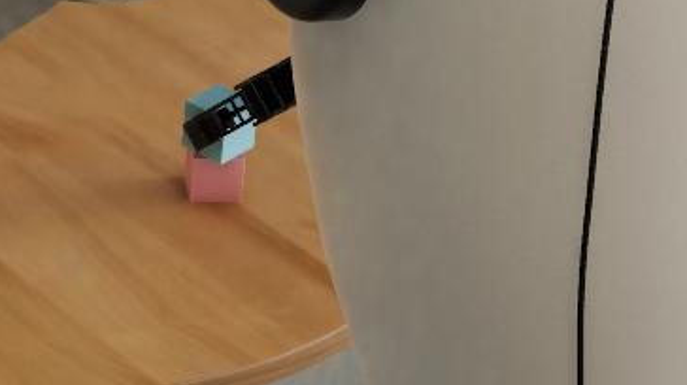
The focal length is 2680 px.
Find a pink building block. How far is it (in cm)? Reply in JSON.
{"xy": [219, 180], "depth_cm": 155.1}
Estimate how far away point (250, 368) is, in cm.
142.1
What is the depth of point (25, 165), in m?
1.58
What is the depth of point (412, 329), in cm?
86.3
